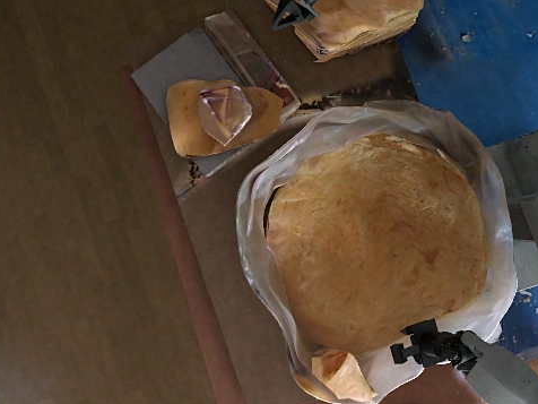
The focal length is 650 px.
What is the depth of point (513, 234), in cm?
205.6
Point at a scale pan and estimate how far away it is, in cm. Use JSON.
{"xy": [198, 53], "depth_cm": 173.1}
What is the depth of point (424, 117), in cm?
171.7
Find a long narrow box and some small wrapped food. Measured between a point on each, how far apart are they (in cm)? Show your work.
Long narrow box: pixel (257, 67), depth ≈ 175.9 cm
Small wrapped food: pixel (226, 104), depth ≈ 166.6 cm
Difference in the image plane ≈ 13.9 cm
Depth difference = 175.9 − 166.6 = 9.3 cm
Distance = √(difference in the image plane² + depth difference²) = √(13.9² + 9.3²) = 16.7 cm
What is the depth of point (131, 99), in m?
1.87
